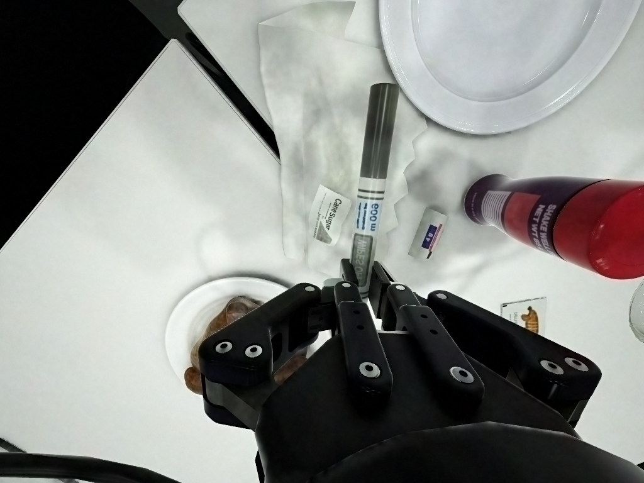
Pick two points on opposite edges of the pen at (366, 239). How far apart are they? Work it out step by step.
Real span: about 1.5 cm
Endpoints: (352, 238), (377, 241)
Span in the image = sqrt((377 - 352)^2 + (241 - 238)^2) = 25 px
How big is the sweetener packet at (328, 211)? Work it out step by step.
Real span: about 4.9 cm
Endpoints: (318, 240), (336, 193)
Span in the image = sqrt((336 - 318)^2 + (240 - 193)^2) = 50 px
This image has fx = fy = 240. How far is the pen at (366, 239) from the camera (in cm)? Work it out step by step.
Distance from the camera = focal length * real span / span in the image = 240 * 1.5 / 25 = 14.4 cm
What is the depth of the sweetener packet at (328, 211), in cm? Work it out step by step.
Distance from the camera = focal length * real span / span in the image = 240 * 4.9 / 50 = 23.5 cm
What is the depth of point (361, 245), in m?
0.147
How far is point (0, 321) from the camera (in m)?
0.280
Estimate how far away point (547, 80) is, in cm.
19.6
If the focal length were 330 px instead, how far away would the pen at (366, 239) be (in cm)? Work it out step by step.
Distance from the camera = focal length * real span / span in the image = 330 * 1.5 / 25 = 19.8 cm
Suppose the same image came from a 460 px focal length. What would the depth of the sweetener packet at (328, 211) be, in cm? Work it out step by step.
Distance from the camera = focal length * real span / span in the image = 460 * 4.9 / 50 = 45.1 cm
